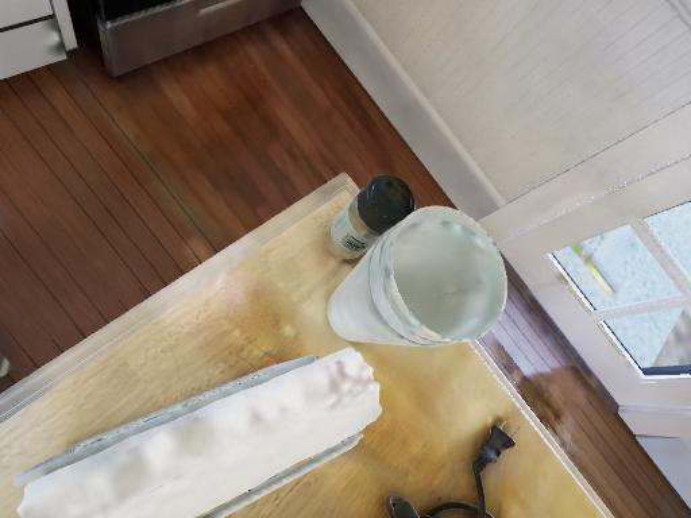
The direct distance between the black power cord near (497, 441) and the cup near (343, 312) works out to 0.21 meters.
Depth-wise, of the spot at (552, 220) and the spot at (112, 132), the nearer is the spot at (112, 132).
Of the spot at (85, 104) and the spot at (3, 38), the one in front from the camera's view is the spot at (3, 38).
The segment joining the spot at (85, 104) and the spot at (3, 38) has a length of 0.24 meters.
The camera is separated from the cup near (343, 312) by 0.35 meters.
